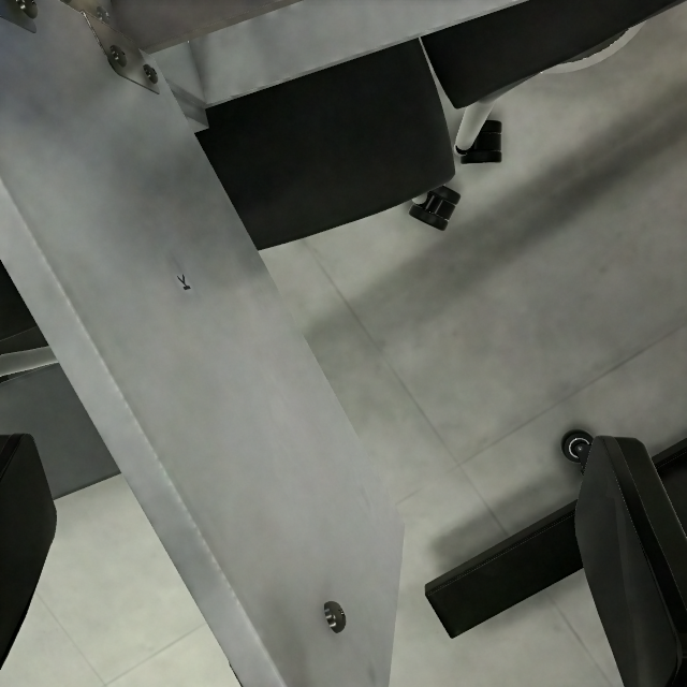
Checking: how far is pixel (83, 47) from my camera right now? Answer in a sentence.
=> That's 24.2 cm.
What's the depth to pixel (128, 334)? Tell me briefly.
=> Estimated at 17.3 cm.
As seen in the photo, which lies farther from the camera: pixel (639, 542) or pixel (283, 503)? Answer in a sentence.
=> My answer is pixel (283, 503).
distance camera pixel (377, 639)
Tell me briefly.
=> Estimated at 23.1 cm.
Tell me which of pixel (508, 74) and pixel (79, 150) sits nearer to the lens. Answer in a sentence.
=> Pretty sure it's pixel (79, 150).
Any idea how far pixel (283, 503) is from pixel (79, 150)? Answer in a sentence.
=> It comes to 11.2 cm.
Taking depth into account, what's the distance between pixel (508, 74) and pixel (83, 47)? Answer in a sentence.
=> I get 30.3 cm.
